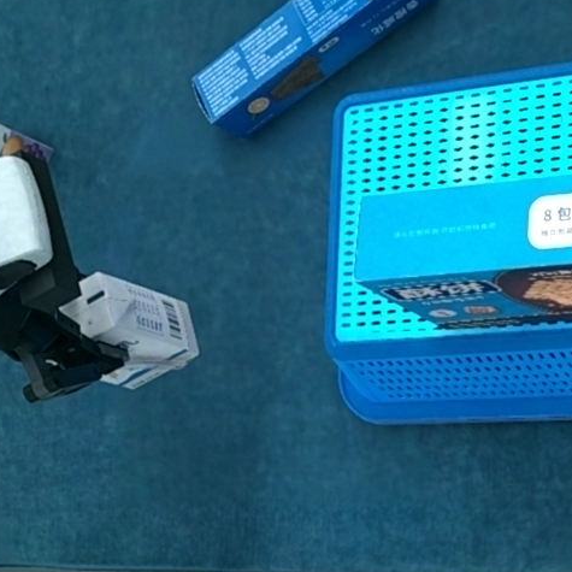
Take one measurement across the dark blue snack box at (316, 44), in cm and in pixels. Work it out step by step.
True span ~ 6.7 cm
Edges: (286, 3), (335, 70)
Span in pixels = sqrt((335 - 286)**2 + (70 - 3)**2) = 83 px
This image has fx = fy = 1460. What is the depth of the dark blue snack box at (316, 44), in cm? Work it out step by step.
Depth = focal length * true span / span in pixels = 1460 * 6.7 / 83 = 117.9 cm
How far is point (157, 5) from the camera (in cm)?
129.7
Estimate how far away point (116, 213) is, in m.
1.29
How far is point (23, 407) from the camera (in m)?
1.31
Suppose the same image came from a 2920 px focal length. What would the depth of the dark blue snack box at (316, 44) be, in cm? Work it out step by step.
Depth = focal length * true span / span in pixels = 2920 * 6.7 / 83 = 235.7 cm
